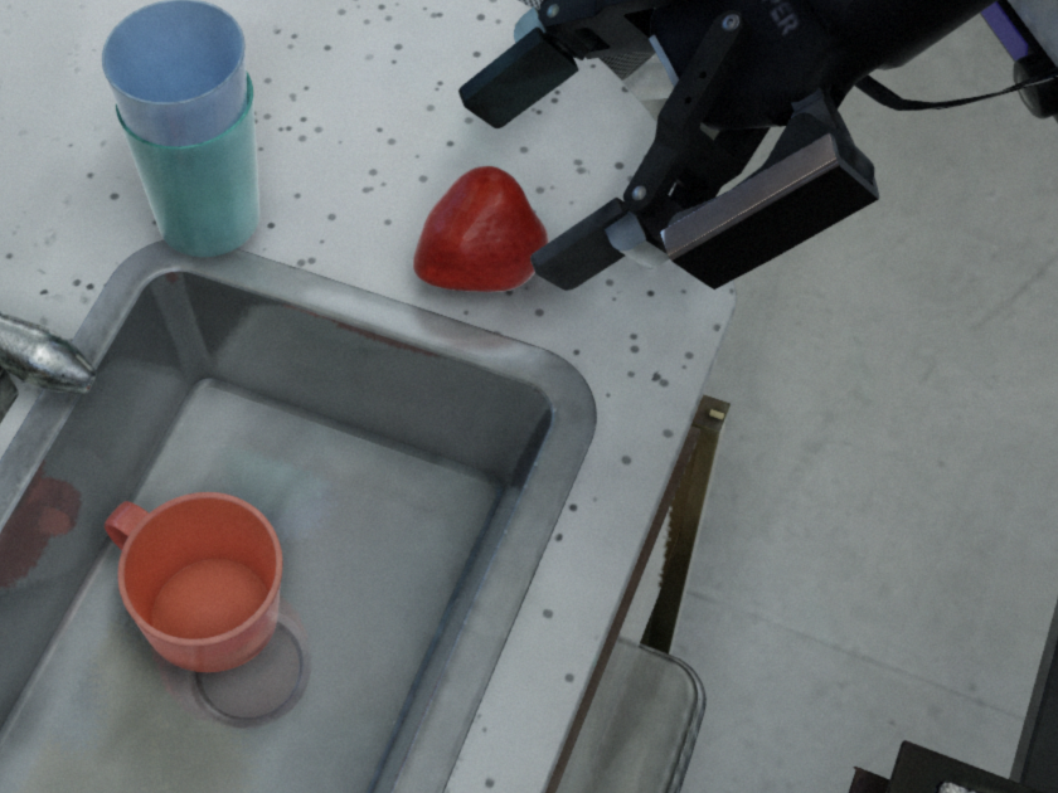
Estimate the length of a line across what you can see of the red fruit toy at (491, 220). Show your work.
Physical size ≈ 4.4 cm
Edges: (459, 290), (512, 176)
Apparent size = sqrt((512 - 459)^2 + (290 - 176)^2) = 126 px
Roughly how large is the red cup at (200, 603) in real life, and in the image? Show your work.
Physical size ≈ 6.4 cm
Edges: (187, 494), (209, 671)
Apparent size = sqrt((209 - 187)^2 + (671 - 494)^2) = 178 px
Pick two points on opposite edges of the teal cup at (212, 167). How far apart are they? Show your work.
Physical size ≈ 4.1 cm
Edges: (143, 186), (256, 156)
Apparent size = sqrt((256 - 143)^2 + (186 - 156)^2) = 117 px
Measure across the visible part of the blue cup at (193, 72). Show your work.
Physical size ≈ 4.8 cm
Edges: (104, 72), (245, 72)
Apparent size = 245 - 104 = 141 px
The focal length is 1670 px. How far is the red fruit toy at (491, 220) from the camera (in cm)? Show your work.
Depth = focal length * physical size / apparent size = 1670 * 4.4 / 126 = 58.3 cm
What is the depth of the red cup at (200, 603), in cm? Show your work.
Depth = focal length * physical size / apparent size = 1670 * 6.4 / 178 = 60.0 cm
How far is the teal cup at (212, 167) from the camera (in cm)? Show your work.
Depth = focal length * physical size / apparent size = 1670 * 4.1 / 117 = 58.5 cm
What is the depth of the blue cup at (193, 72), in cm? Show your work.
Depth = focal length * physical size / apparent size = 1670 * 4.8 / 141 = 56.9 cm
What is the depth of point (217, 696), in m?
0.602
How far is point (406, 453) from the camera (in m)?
0.643
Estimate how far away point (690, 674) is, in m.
0.656
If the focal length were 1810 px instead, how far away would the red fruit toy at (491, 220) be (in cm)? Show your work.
Depth = focal length * physical size / apparent size = 1810 * 4.4 / 126 = 63.2 cm
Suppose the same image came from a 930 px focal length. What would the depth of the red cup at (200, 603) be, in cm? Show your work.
Depth = focal length * physical size / apparent size = 930 * 6.4 / 178 = 33.4 cm
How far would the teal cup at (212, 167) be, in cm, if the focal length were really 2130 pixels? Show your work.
Depth = focal length * physical size / apparent size = 2130 * 4.1 / 117 = 74.6 cm
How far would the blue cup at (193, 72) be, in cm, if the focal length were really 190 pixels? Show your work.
Depth = focal length * physical size / apparent size = 190 * 4.8 / 141 = 6.5 cm
